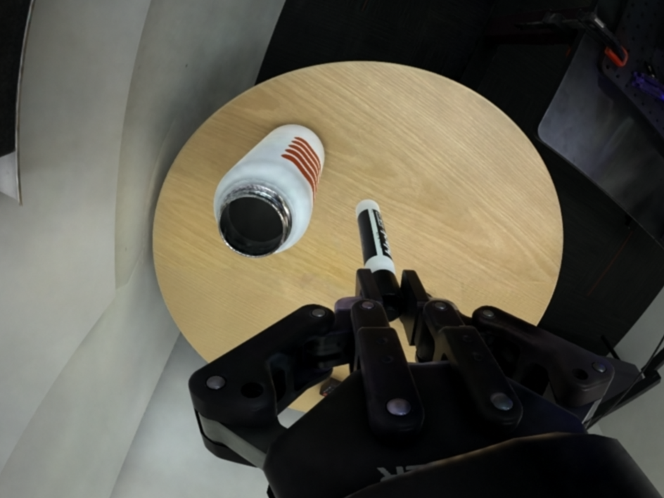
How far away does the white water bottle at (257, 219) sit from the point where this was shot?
About 37.0 centimeters
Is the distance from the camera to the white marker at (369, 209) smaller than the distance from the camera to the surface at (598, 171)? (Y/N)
Y
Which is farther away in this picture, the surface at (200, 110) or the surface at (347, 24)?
The surface at (347, 24)
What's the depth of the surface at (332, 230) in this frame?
About 52.7 centimeters
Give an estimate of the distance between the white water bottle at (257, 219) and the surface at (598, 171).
About 53.0 centimeters
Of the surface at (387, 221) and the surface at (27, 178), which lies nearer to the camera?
The surface at (27, 178)
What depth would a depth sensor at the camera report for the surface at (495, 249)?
About 53.0 centimeters
